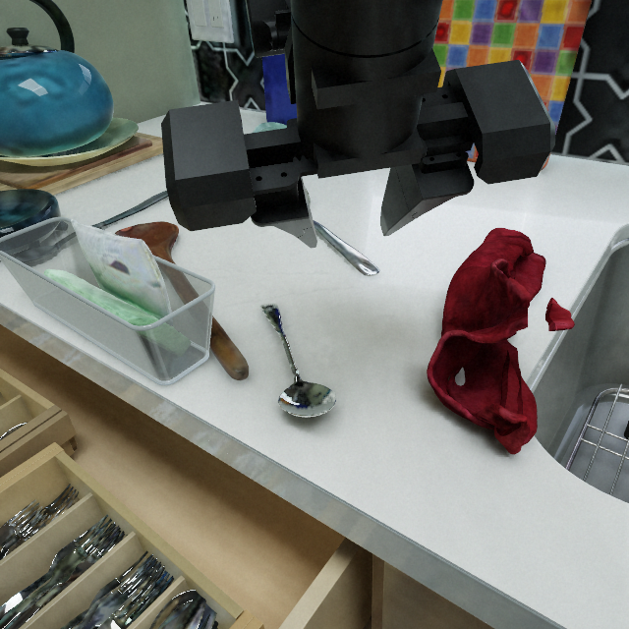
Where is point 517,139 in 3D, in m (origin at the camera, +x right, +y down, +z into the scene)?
(0.095, -0.082, 0.253)

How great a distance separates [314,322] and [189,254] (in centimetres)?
19.3

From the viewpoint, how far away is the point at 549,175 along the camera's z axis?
0.71 meters

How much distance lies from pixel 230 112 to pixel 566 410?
1.897 feet

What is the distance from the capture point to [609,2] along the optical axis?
64.8 cm

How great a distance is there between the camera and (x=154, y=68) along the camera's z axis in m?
1.03

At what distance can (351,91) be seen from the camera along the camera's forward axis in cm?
20.5

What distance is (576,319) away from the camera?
504 mm

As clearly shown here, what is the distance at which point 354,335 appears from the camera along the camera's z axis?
0.44 m

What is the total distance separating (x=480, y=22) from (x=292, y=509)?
2.134ft

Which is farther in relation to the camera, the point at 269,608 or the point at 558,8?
the point at 558,8

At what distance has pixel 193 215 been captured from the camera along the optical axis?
0.25m

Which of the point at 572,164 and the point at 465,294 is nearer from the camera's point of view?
the point at 465,294

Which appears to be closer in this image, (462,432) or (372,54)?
(372,54)

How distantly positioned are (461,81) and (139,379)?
0.993ft

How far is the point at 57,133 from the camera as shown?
0.73m

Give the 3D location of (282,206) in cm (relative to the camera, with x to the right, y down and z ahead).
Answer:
(-1.6, -5.4, 27.2)

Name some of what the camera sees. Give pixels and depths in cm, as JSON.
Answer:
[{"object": "red cloth", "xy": [486, 362], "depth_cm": 38.7}, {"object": "wooden board", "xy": [134, 159], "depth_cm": 82.5}, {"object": "blue kettle", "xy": [30, 87], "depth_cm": 70.2}, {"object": "sink rack", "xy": [574, 453], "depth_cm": 60.1}, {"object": "silver spoon", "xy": [307, 406], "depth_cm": 37.6}]
